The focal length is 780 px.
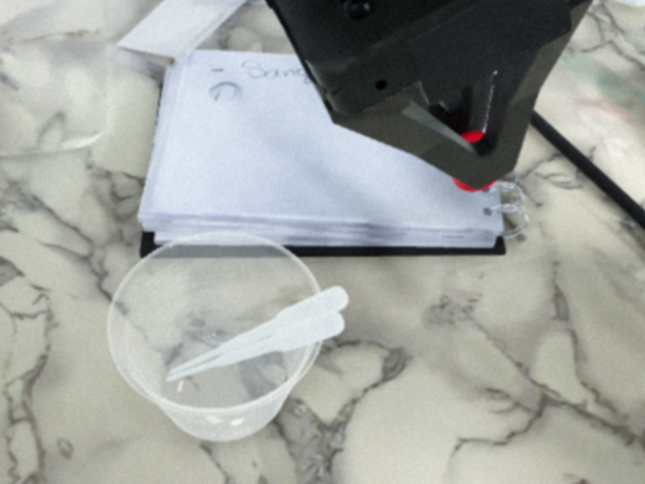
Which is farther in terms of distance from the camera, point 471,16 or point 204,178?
point 204,178

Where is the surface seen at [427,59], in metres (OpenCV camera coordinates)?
(0.019, -0.033, 0.141)

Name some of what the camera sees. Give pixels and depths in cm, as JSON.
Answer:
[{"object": "black pencil", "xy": [575, 160], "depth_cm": 37.2}, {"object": "clear plastic sleeve", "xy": [217, 3], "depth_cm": 40.9}, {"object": "translucent plastic utensil", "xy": [292, 338], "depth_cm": 25.0}]

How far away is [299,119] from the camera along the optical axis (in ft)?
1.194

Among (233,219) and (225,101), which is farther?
(225,101)

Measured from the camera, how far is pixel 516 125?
0.214 metres

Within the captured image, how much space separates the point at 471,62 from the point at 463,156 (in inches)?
2.92

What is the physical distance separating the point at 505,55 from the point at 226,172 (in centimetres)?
21.0

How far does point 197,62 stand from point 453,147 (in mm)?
210

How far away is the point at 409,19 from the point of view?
13.5 cm

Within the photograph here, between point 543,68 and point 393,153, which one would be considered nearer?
point 543,68

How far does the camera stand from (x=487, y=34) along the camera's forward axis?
0.141 meters

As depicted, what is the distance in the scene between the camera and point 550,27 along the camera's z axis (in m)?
0.144

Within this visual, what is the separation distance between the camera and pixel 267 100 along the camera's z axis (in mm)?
371

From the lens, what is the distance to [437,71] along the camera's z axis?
14.3 cm

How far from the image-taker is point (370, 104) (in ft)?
0.475

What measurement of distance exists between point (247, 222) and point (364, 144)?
0.067 metres

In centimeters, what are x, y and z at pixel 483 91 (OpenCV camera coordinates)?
(4.8, -4.5, 23.3)
